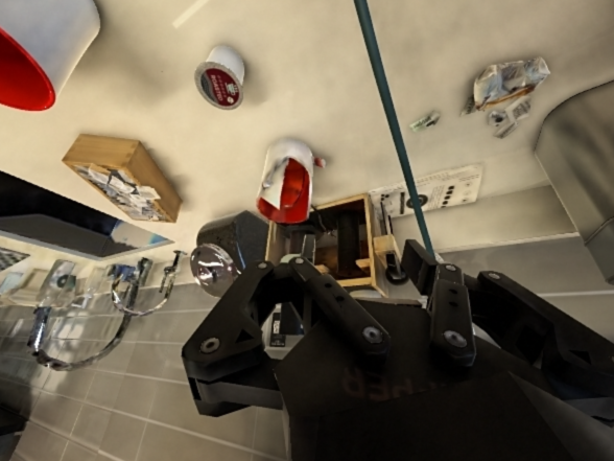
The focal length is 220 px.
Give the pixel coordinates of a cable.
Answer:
(369, 28)

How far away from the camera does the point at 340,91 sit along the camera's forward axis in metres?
0.289

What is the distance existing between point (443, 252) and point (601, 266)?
0.751ft

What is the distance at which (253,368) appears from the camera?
0.071 metres

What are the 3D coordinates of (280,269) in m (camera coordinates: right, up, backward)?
(-0.014, -0.021, -0.119)

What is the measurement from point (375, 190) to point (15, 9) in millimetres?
462

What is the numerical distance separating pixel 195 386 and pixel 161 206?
1.518ft

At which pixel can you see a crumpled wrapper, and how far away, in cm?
[524,79], 23.5 cm

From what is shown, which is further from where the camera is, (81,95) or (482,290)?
(81,95)

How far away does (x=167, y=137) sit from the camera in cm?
37.2

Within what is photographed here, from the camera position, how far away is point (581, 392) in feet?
0.205

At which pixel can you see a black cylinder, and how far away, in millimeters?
(350, 219), 503 millimeters

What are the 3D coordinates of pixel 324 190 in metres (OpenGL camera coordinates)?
(0.039, 0.084, -0.472)

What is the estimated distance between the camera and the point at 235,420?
21.16 inches

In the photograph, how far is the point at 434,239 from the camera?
47.6cm

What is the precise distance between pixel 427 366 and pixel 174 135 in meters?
0.436

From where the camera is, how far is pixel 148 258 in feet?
3.046

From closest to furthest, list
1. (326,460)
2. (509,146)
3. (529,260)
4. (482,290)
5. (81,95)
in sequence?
(326,460)
(482,290)
(81,95)
(509,146)
(529,260)

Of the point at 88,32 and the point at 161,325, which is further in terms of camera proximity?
the point at 161,325

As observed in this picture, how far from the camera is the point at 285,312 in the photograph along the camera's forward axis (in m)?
0.474
